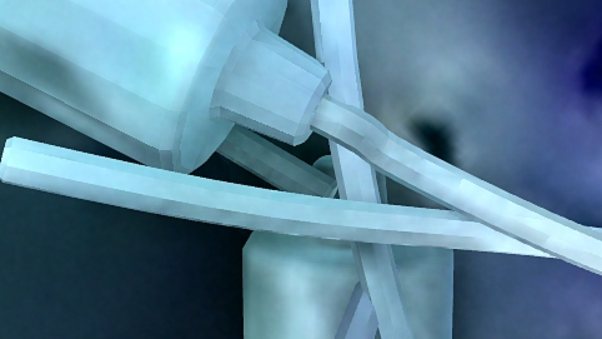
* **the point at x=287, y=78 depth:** 82 millimeters
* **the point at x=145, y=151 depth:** 82 millimeters
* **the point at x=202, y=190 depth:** 77 millimeters
